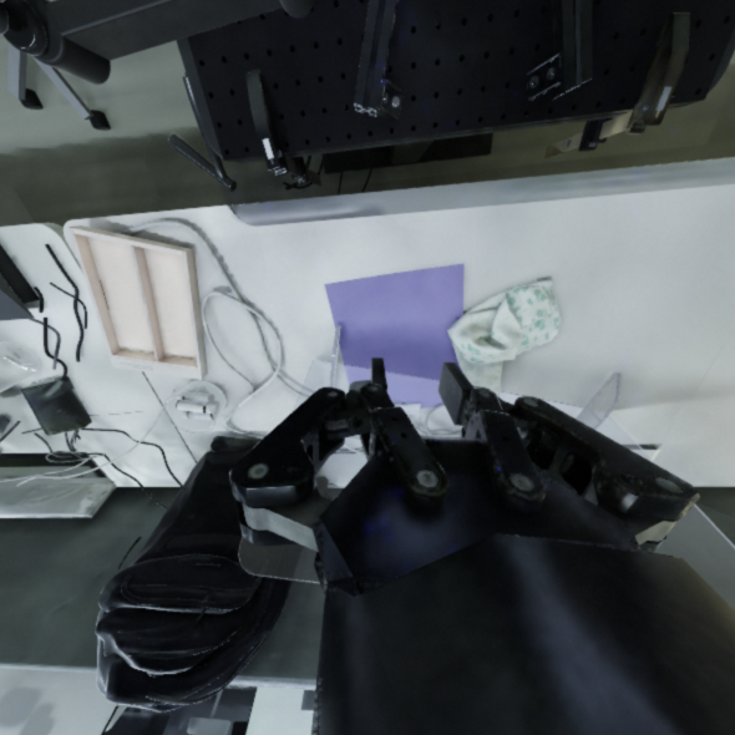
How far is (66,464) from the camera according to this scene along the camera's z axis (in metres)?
0.899

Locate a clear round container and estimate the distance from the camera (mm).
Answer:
(212, 401), 622 mm

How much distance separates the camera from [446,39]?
33.2cm

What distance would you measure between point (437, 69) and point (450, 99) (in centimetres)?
3.4

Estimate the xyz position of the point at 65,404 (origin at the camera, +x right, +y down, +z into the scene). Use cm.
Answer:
(-76.2, 9.2, 67.5)

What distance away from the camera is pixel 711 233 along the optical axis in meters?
0.448

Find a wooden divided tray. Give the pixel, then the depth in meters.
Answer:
(133, 279), 0.521 meters

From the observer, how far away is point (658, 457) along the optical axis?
2.325ft

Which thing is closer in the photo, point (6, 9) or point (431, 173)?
point (6, 9)

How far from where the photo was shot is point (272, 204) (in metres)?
0.466

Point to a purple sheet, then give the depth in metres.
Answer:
(424, 314), 0.539 metres

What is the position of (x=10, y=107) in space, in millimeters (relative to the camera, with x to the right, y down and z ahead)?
(-1276, -930, 970)

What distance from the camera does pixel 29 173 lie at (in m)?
1.070

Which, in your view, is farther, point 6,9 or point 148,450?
point 148,450

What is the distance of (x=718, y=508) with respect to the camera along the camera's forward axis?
0.746m

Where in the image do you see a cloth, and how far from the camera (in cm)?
[496, 340], 50.8 cm

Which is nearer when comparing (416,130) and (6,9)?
(6,9)

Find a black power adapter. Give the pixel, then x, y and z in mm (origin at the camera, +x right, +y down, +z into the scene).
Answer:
(64, 414), at (-785, 120, 692)

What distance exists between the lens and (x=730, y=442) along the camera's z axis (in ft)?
2.201

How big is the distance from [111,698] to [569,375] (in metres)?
1.012

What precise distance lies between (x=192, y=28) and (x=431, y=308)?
444 millimetres

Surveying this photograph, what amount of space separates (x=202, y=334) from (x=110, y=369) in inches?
11.19
